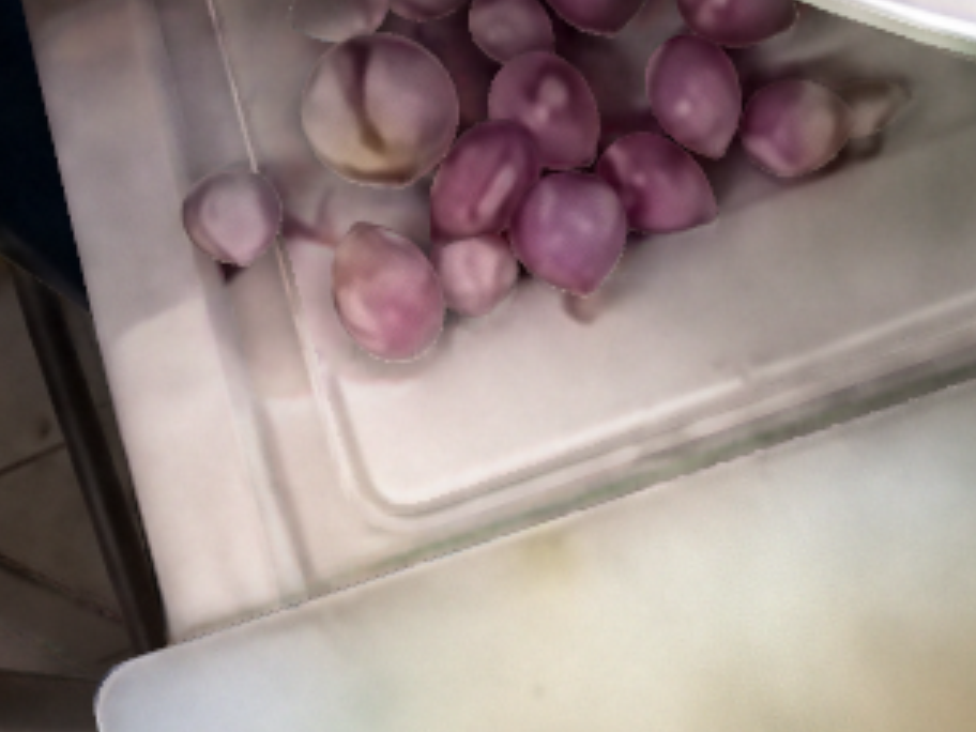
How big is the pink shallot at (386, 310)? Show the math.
Actual size ≈ 2.9 cm
Endpoints: (386, 228), (386, 362)
Size in the image = 362 − 228 = 134 px
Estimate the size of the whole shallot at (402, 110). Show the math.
Actual size ≈ 3.4 cm
Endpoints: (301, 110), (459, 110)
Size in the image = 459 − 301 = 158 px
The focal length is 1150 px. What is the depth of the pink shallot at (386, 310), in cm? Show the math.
Distance from the camera = focal length × actual size / size in the image = 1150 × 2.9 / 134 = 24.9 cm
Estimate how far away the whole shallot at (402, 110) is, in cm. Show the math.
Distance from the camera = focal length × actual size / size in the image = 1150 × 3.4 / 158 = 24.7 cm
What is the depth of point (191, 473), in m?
0.262
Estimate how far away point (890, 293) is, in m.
0.260
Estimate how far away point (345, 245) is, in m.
0.250
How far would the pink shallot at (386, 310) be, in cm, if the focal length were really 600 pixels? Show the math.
Distance from the camera = focal length × actual size / size in the image = 600 × 2.9 / 134 = 13.0 cm
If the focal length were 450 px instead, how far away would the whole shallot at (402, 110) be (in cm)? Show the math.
Distance from the camera = focal length × actual size / size in the image = 450 × 3.4 / 158 = 9.7 cm
